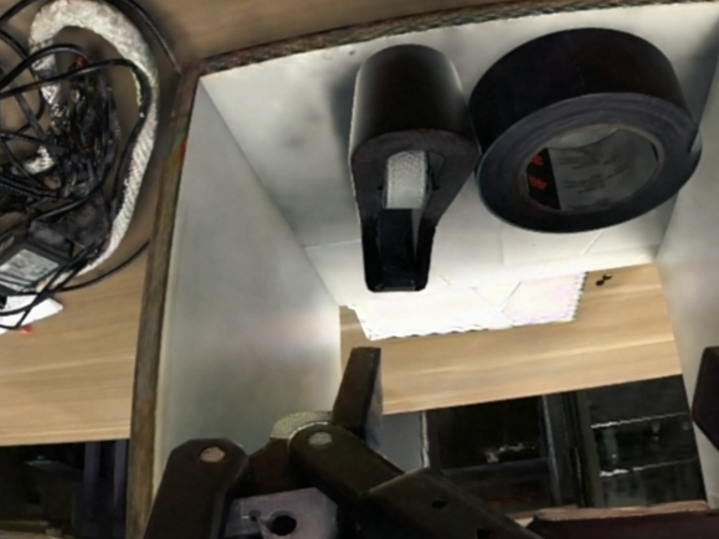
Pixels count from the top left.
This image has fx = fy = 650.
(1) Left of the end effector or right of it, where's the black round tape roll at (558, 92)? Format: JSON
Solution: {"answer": "right"}
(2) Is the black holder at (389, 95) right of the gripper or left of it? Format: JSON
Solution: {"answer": "left"}
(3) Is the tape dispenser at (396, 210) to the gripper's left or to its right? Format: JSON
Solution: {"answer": "left"}
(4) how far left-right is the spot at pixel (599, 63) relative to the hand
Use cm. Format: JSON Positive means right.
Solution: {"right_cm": 5.9}
